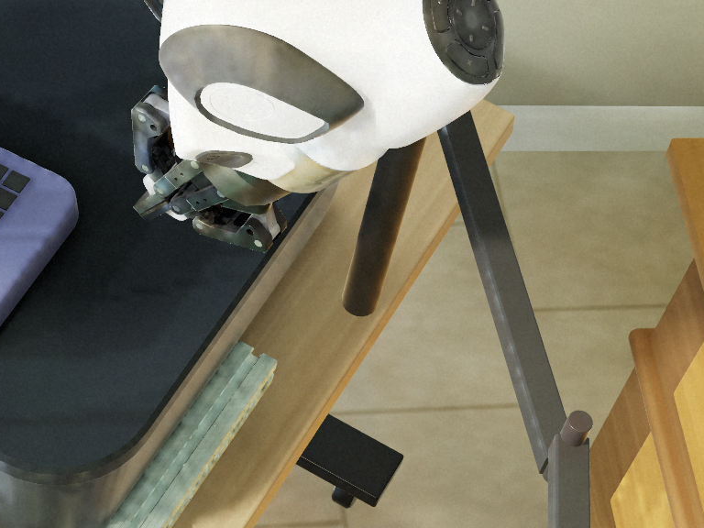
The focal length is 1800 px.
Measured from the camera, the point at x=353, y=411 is 2.41 m away.
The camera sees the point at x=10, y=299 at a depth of 1.33 m.
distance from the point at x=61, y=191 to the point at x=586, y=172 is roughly 1.46 m
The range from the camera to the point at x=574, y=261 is 2.62 m.
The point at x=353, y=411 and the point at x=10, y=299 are 1.13 m apart.
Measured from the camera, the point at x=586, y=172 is 2.72 m away.
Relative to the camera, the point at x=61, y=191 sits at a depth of 1.38 m.
